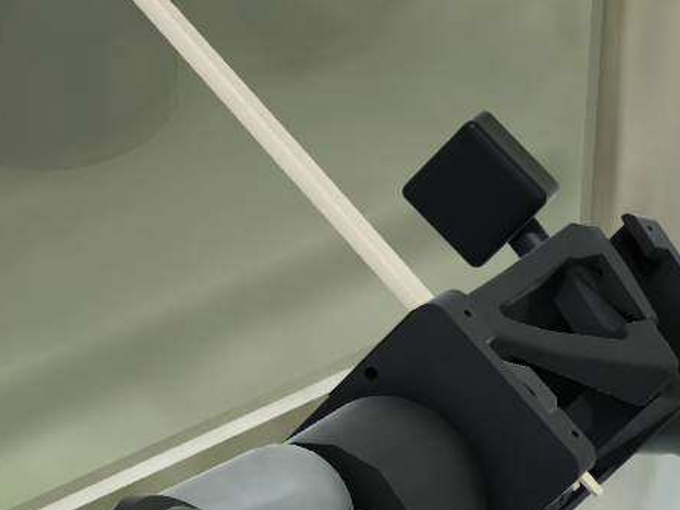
Could you work out the distance between point (x=239, y=442) and point (x=392, y=362)?
1. 35.2 inches
2. 57.5 inches
3. 21.5 inches
3
Of point (x=580, y=404) and point (x=343, y=402), which one is farther from the camera?
1. point (x=580, y=404)
2. point (x=343, y=402)
1
Does point (x=392, y=362) fall at a range of less than 20 inches from the camera?
1. Yes
2. No
2
How far apart, point to point, are point (x=457, y=399) and point (x=580, y=404)?
1. 4.2 inches
2. 7.3 inches
2
How far does the camera sit from point (x=647, y=436)?
1. 21.0 inches
2. 36.4 inches
2
